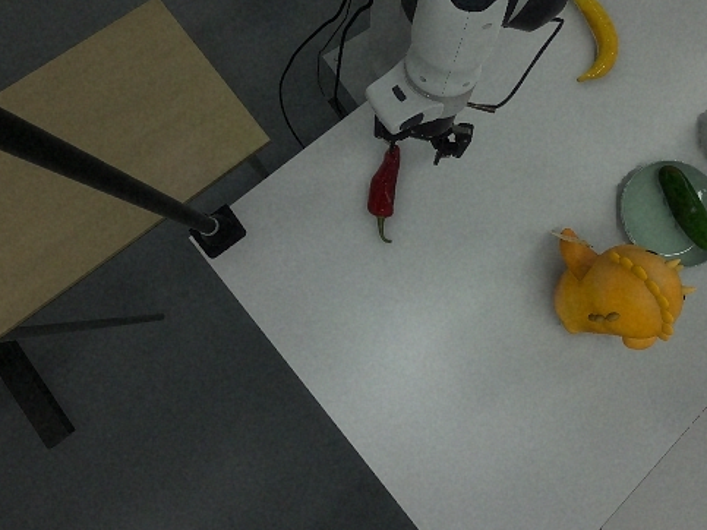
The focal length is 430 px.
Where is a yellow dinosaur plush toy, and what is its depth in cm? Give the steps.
Pixel: (622, 287)
Opposite edges: (604, 333), (626, 244)
Size in pixels = √((626 - 604)² + (333 - 244)²) = 92 px
Physical size ≈ 13.1 cm
Distance = focal length · physical size / size in pixels = 430 · 13.1 / 92 = 61.2 cm
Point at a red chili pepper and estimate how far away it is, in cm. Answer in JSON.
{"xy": [376, 202], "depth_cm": 74.3}
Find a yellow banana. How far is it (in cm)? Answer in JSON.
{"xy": [602, 31], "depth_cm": 85.1}
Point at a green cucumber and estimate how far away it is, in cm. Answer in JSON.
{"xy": [668, 176], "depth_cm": 78.9}
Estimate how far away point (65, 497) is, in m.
1.315
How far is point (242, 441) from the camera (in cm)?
137.5
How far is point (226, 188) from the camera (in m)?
1.537
